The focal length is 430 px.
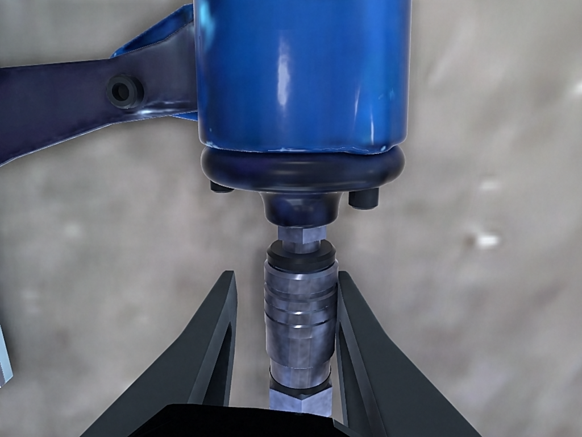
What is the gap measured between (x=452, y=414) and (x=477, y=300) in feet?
0.302

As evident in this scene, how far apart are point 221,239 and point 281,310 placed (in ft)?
0.148

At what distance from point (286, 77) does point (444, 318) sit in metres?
0.114

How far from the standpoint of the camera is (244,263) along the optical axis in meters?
0.156

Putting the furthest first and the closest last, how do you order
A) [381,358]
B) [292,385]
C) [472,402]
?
[472,402]
[292,385]
[381,358]

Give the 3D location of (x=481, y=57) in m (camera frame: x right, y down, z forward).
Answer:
(0.062, -0.052, 0.140)

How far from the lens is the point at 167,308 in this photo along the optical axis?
0.525ft

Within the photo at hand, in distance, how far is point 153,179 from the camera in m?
0.149

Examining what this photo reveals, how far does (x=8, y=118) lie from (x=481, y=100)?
0.493ft

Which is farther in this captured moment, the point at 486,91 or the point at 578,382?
the point at 578,382

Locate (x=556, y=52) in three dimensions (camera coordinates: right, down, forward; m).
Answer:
(0.086, -0.054, 0.140)

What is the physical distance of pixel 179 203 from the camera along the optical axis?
15.1 centimetres

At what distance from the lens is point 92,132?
0.145 metres

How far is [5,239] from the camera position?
0.154 meters

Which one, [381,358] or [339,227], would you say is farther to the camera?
[339,227]

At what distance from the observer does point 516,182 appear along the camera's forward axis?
0.491ft

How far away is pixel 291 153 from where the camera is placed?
0.098m
